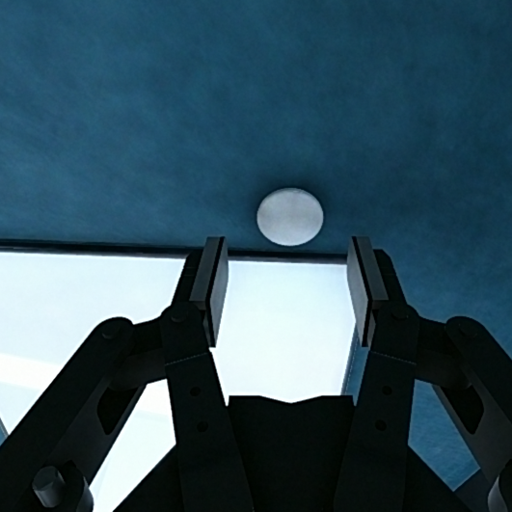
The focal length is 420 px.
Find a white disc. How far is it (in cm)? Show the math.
Pixel: (296, 223)
Endpoints: (257, 216), (323, 216)
Apparent size = 323 − 257 = 66 px
Actual size ≈ 2.9 cm
Distance = focal length × actual size / apparent size = 420 × 2.9 / 66 = 18.5 cm
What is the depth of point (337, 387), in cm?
25.3
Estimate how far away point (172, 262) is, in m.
0.202
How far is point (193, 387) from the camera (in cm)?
10.0
